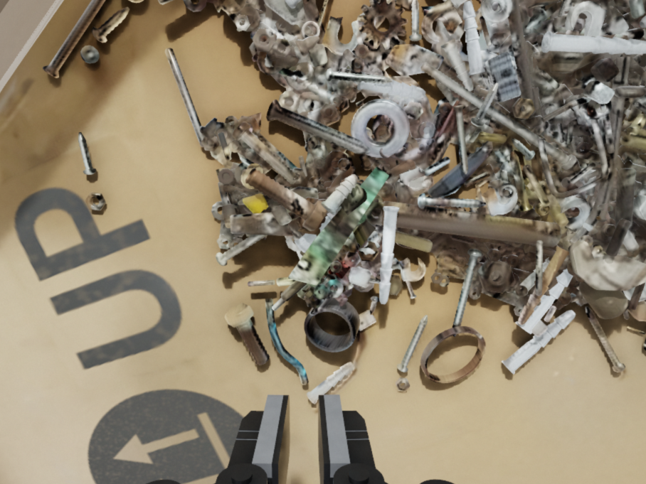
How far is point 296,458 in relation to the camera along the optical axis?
0.242 metres

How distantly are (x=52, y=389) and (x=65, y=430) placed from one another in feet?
0.071

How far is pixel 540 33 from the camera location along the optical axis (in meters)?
0.202

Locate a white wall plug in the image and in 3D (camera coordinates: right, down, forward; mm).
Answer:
(388, 244), at (26, 1, 201)

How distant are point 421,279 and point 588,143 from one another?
8.6cm

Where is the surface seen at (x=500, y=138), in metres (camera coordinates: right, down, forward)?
(0.071, -0.041, 0.205)

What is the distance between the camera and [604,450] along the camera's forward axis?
248 mm

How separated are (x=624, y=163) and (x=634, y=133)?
12 mm

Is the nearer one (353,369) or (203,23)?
(203,23)

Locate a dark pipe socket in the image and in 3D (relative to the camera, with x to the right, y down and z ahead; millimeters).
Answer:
[319, 337], at (-1, 42, 223)

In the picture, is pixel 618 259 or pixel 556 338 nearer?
pixel 618 259

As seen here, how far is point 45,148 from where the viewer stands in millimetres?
206

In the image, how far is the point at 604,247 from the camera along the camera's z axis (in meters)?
0.214

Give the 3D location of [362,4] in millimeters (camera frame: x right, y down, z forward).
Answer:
(16, -94, 201)

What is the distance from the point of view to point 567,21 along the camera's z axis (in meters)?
0.196

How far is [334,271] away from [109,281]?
101 mm

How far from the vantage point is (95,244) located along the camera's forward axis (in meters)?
0.217

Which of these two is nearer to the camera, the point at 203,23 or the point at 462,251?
the point at 203,23

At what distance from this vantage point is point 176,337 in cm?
22.9
